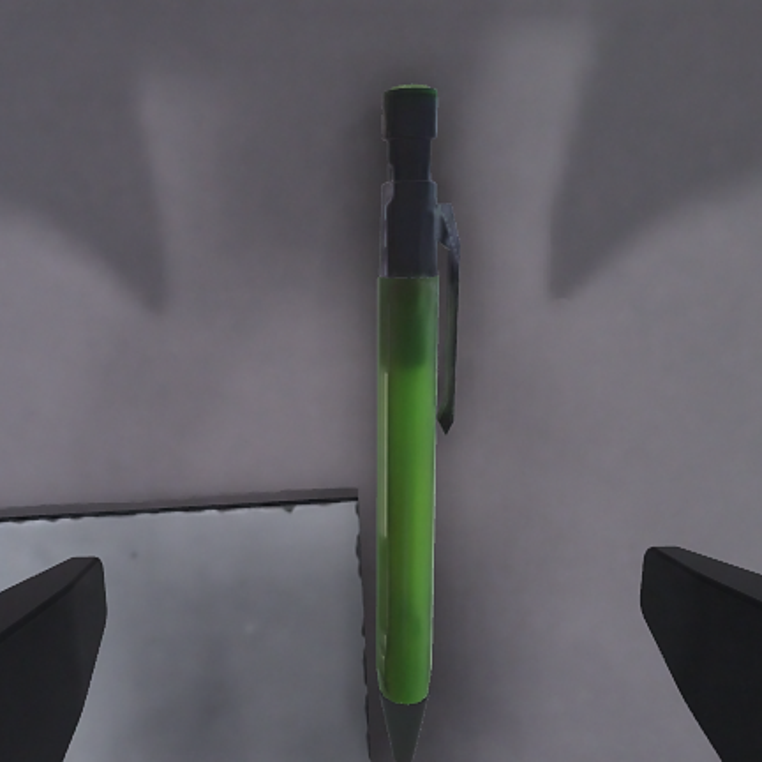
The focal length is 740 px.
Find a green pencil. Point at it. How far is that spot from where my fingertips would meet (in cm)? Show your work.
Where the fingertips would meet: pixel (371, 587), depth ≈ 10.9 cm
Green pencil: pixel (399, 614), depth ≈ 15.9 cm
Forward = object depth − fingertip depth = 15.9 − 10.9 = 5.0 cm
Right of the fingertips ≈ 1.1 cm
Down from the fingertips ≈ 2.0 cm
Straight-line distance = √(forward² + right² + down²) = √(5.0² + 1.1² + 2.0²) = 5.5 cm
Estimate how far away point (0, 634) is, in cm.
7.7
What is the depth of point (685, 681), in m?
0.095
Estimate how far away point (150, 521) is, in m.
0.163
